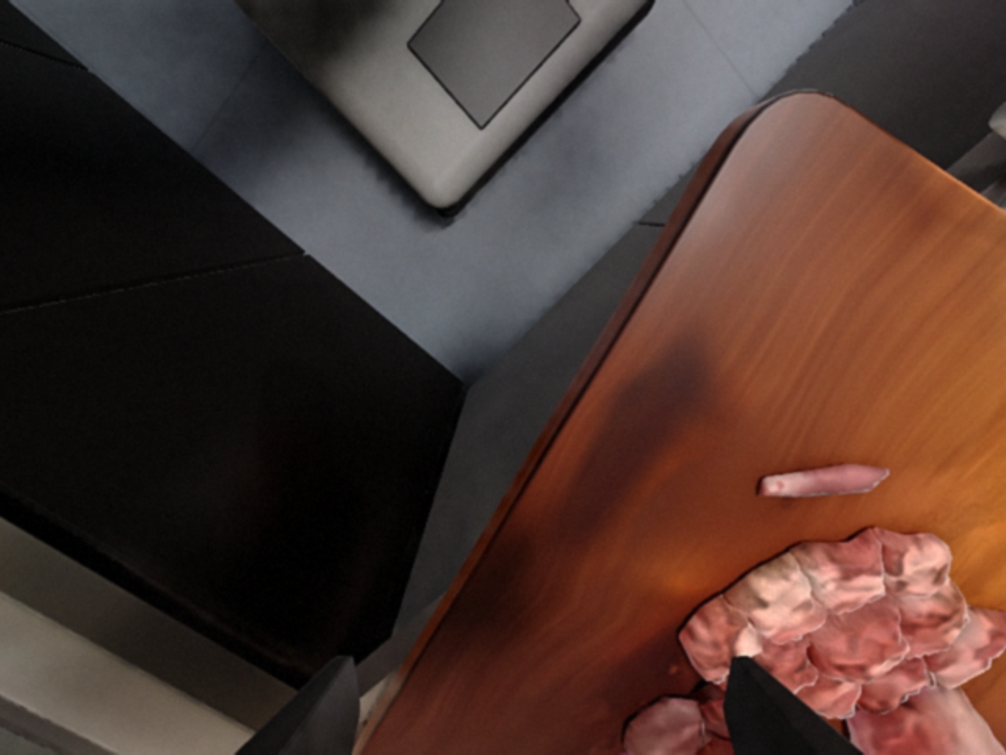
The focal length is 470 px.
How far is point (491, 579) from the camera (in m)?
0.20
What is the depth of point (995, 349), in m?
0.17
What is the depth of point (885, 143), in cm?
14.9
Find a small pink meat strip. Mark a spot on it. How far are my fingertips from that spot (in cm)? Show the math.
Where the fingertips would meet: pixel (542, 680), depth ≈ 8.6 cm
Small pink meat strip: pixel (838, 480), depth ≈ 18.3 cm
Forward = object depth − fingertip depth = 18.3 − 8.6 = 9.7 cm
Right of the fingertips ≈ 11.9 cm
Down from the fingertips ≈ -1.6 cm
Total distance = √(forward² + right² + down²) = √(9.7² + 11.9² + (-1.6)²) = 15.4 cm
